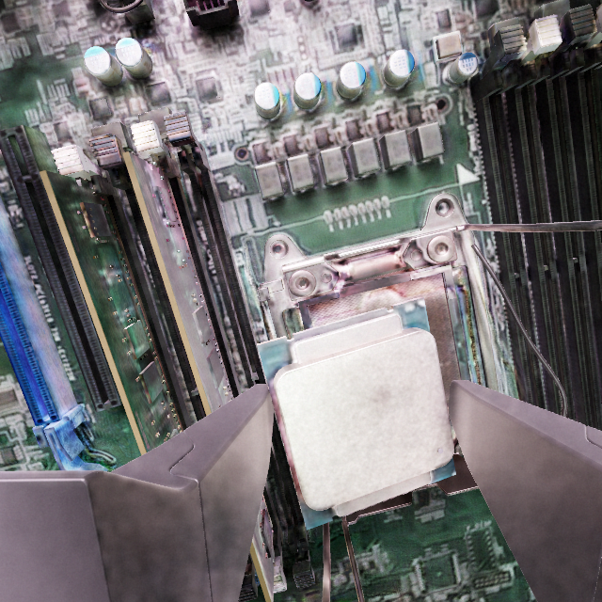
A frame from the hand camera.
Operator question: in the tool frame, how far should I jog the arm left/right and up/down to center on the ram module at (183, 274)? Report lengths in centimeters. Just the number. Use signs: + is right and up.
(-5.0, 3.2)
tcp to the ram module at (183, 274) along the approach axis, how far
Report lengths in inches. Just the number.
0.6
